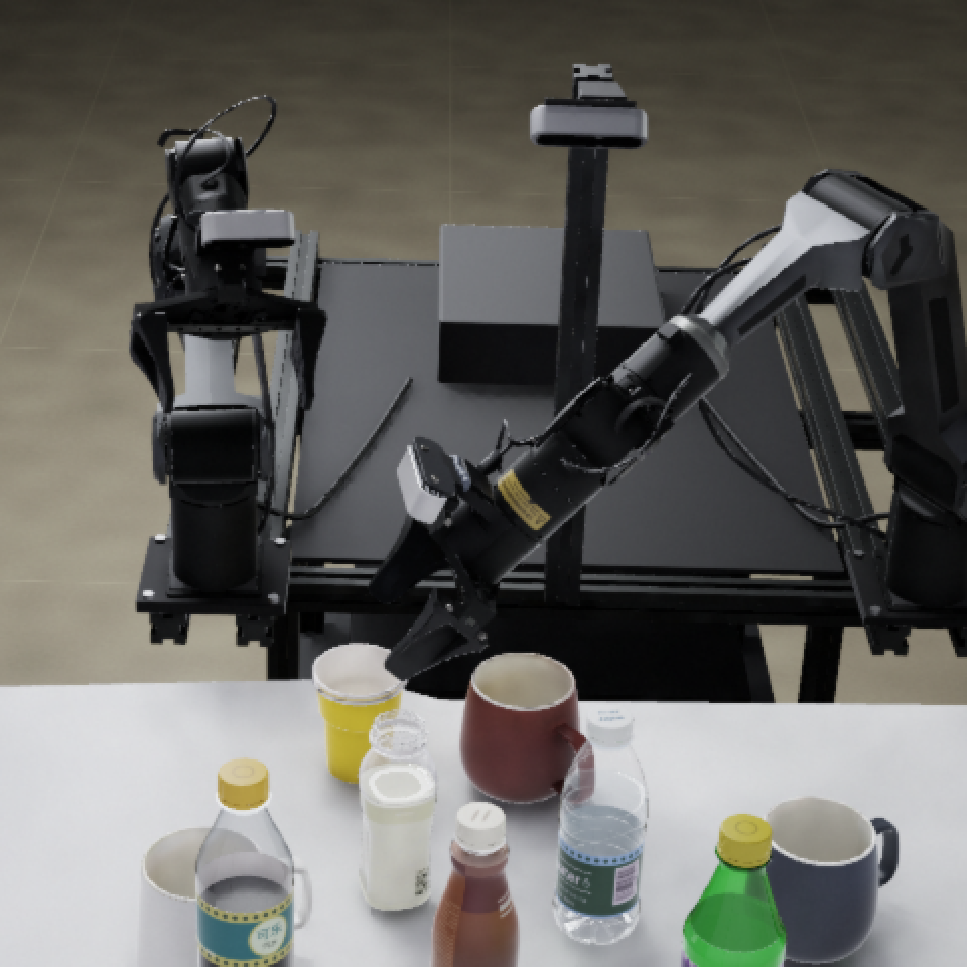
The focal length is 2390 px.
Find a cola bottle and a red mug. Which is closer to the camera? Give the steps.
Cola bottle: at (228, 933), depth: about 144.3 cm
Red mug: at (504, 734), depth: about 177.2 cm
Compare the depths: 144.3 < 177.2
Answer: cola bottle
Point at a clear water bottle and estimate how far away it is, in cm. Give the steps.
Pixel: (603, 909)
Opposite edges: (558, 821), (646, 827)
Size in pixels = sqrt((646 - 558)^2 + (827 - 821)^2) = 88 px
Physical size: about 6.0 cm
Distance = focal length * physical size / size in pixels = 2390 * 6.0 / 88 = 163.0 cm
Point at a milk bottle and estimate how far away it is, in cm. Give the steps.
Pixel: (409, 766)
Opposite edges: (397, 709), (397, 910)
Size in pixels = 910 - 709 = 201 px
Physical size: about 14.7 cm
Distance = focal length * physical size / size in pixels = 2390 * 14.7 / 201 = 174.8 cm
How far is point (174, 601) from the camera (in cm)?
199.0
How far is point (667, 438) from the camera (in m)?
2.354
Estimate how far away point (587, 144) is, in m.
1.828
